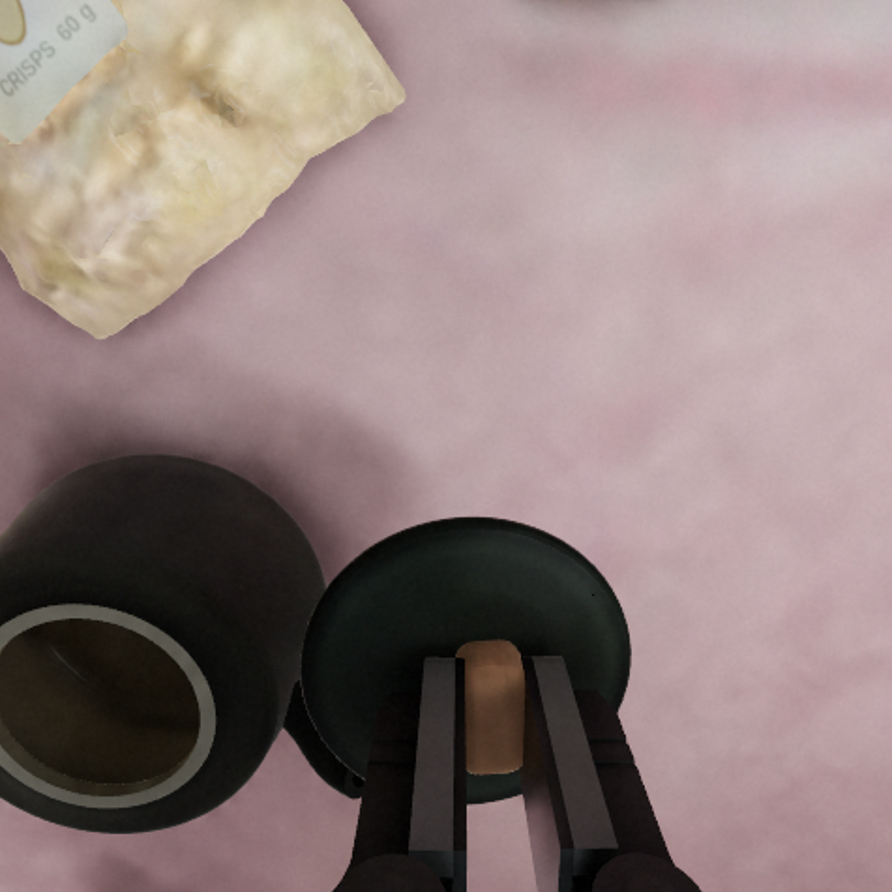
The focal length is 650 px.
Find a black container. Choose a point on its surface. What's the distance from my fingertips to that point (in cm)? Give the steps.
Where the fingertips would meet: at (493, 733), depth ≈ 10.5 cm
Black container: at (132, 666), depth ≈ 20.9 cm
Ahead = object depth - fingertip depth = 20.9 - 10.5 = 10.4 cm
Right of the fingertips ≈ -10.9 cm
Down from the fingertips ≈ 3.0 cm
Distance = sqrt(ahead^2 + right^2 + down^2) = sqrt(10.4^2 + (-10.9)^2 + 3.0^2) = 15.4 cm
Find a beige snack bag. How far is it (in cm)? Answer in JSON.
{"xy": [4, 32], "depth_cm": 13.7}
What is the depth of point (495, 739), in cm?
10.4
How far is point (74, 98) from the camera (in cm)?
13.9
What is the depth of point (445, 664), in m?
0.104
